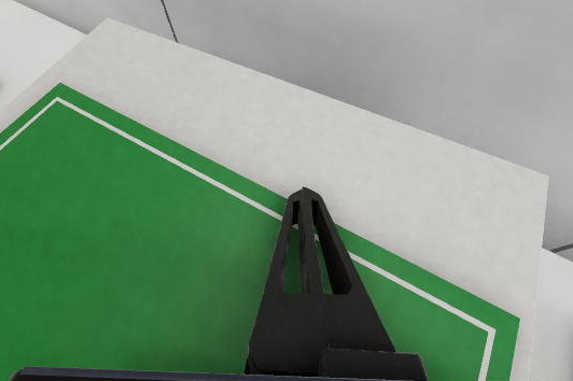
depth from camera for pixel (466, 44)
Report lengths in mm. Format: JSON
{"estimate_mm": 169}
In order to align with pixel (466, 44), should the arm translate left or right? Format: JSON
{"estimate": "right"}
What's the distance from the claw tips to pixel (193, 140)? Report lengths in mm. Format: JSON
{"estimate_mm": 64}
